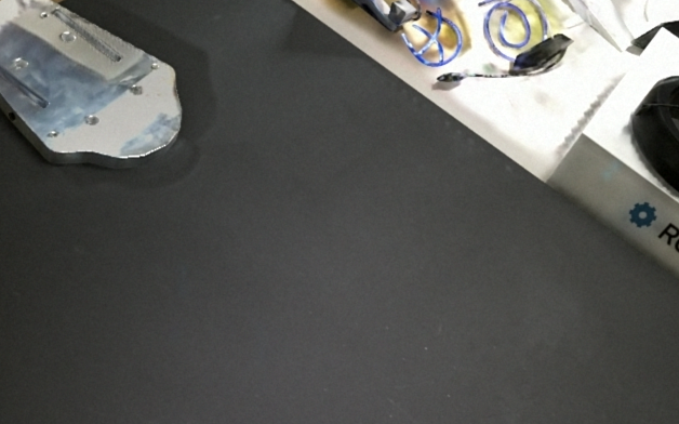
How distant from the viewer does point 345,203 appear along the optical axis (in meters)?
1.17

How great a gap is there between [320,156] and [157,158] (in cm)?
19.0

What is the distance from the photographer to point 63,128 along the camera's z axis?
108.4 cm

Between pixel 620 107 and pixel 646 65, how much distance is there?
118mm

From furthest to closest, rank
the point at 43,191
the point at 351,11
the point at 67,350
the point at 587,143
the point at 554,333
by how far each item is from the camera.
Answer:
the point at 351,11
the point at 587,143
the point at 554,333
the point at 43,191
the point at 67,350

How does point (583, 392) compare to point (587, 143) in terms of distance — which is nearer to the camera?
point (583, 392)

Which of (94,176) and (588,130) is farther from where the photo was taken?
(588,130)

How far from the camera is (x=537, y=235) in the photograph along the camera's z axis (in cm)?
124.4

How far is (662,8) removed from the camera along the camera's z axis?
1.71 m

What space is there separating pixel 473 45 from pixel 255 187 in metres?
0.48

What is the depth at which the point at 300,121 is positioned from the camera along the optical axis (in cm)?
122.9

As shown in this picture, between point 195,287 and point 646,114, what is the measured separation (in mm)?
594

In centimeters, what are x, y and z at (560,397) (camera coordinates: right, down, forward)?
(23.6, 19.8, 110.4)

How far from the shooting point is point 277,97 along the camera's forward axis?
124.1 cm

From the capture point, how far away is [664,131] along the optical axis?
4.016 ft

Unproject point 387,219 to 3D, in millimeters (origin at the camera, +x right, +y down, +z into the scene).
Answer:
(55, 8, 1180)

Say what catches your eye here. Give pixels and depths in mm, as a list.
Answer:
- silver metal plate (40, 61): 1130 mm

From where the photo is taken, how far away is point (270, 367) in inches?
39.87
